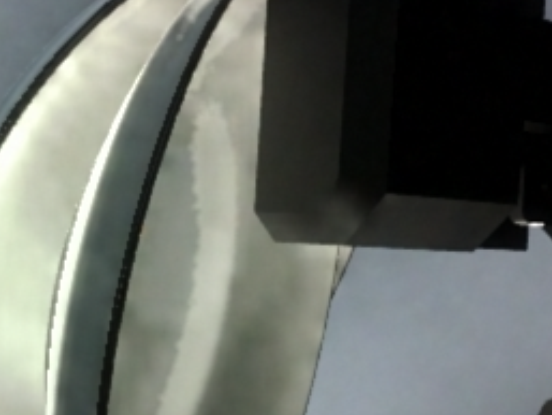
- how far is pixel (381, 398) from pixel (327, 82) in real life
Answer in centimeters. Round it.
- A string stretched from pixel (327, 82) to pixel (381, 398) would measure 32 cm.
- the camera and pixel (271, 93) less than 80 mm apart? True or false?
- False.
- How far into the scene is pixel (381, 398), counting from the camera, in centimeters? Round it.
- The camera is separated from pixel (381, 398) by 46 cm.
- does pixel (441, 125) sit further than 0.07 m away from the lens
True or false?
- True.
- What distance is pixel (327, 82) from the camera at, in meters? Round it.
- The distance between the lens and pixel (327, 82) is 0.16 m.
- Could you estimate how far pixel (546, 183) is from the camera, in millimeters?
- Looking through the camera, pixel (546, 183) is about 208 mm away.
